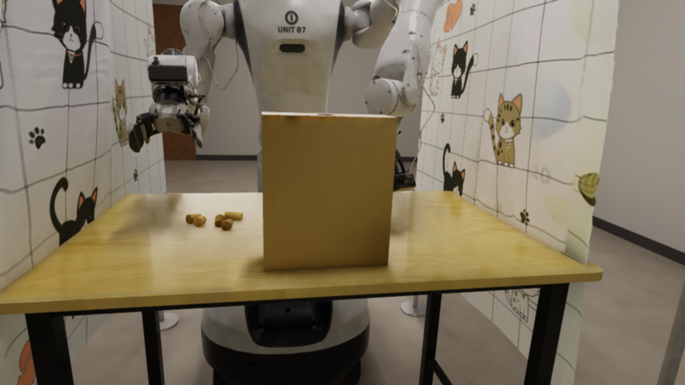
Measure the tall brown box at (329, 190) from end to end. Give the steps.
True size: about 27.1 cm
Edges: (329, 113), (329, 268)
Size in the image = 268 - 113 = 155 px
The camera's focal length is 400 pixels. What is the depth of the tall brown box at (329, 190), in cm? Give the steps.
Depth = focal length * true size / size in the image = 400 * 27.1 / 155 = 69.9 cm
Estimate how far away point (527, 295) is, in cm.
95.0
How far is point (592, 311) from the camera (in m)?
2.048
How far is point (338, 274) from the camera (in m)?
0.696
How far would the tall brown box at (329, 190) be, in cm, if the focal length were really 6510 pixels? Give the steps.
Depth = focal length * true size / size in the image = 6510 * 27.1 / 155 = 1138.2 cm
